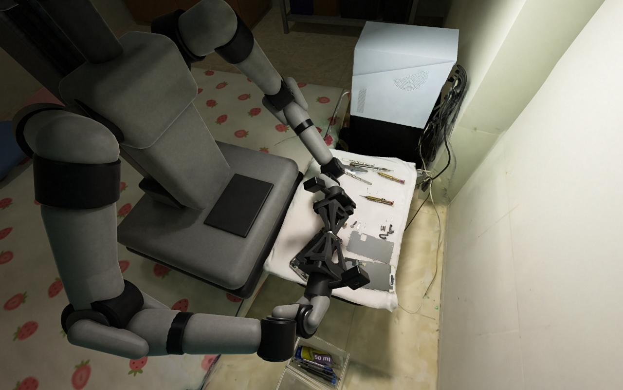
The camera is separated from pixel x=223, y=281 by 68.1 cm.
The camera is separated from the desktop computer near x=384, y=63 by 72.5 cm.
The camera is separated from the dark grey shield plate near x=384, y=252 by 72.5 cm.
